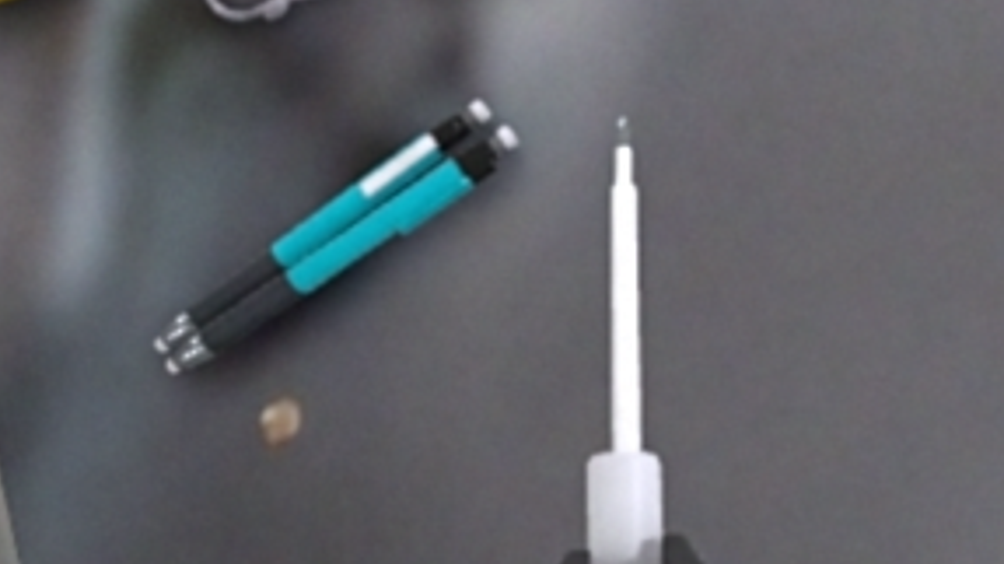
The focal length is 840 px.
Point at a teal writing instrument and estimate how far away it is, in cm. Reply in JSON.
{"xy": [449, 138], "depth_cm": 28.7}
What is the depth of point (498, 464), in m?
0.258
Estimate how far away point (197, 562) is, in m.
0.270
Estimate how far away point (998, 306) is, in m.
0.239
